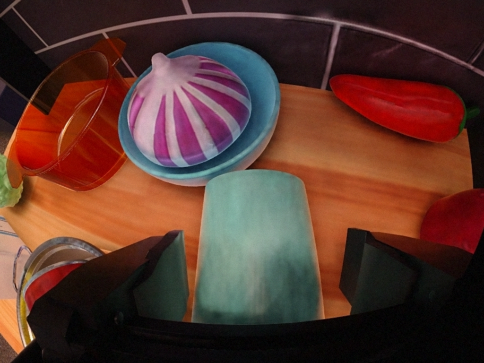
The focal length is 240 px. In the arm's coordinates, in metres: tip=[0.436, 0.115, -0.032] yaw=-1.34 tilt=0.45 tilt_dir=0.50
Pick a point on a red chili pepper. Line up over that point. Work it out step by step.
Red chili pepper: pixel (403, 105)
Where the gripper would land: (269, 259)
Offset right in the picture ≈ 0.066 m
Offset up in the picture ≈ 0.062 m
Picture right, in the arm's axes = (cos(yaw), sin(yaw)) = (cos(-1.34), sin(-1.34)) = (0.229, -0.973)
Picture up, in the arm's axes = (-sin(yaw), cos(yaw)) = (0.973, 0.229)
Move = offset right × picture right + offset up × picture up = 0.066 × (0.229, -0.973) + 0.062 × (0.973, 0.229) = (0.075, -0.050) m
Target = tip + move = (0.436, 0.115) + (0.075, -0.050) = (0.511, 0.065) m
Length of the move = √(0.075² + (-0.050)²) = 0.090 m
Lined up before the move (within 0.02 m)? 0.090 ≥ 0.02, so no
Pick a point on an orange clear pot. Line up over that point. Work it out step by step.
Orange clear pot: pixel (76, 96)
Where the gripper would land: (269, 259)
Offset right in the picture ≈ -0.133 m
Offset up in the picture ≈ 0.104 m
Picture right, in the arm's axes = (cos(yaw), sin(yaw)) = (cos(-1.34), sin(-1.34)) = (0.229, -0.973)
Picture up, in the arm's axes = (-sin(yaw), cos(yaw)) = (0.973, 0.229)
Move = offset right × picture right + offset up × picture up = -0.133 × (0.229, -0.973) + 0.104 × (0.973, 0.229) = (0.071, 0.153) m
Target = tip + move = (0.436, 0.115) + (0.071, 0.153) = (0.507, 0.268) m
Length of the move = √(0.071² + 0.153²) = 0.169 m
Lined up before the move (within 0.02 m)? 0.169 ≥ 0.02, so no
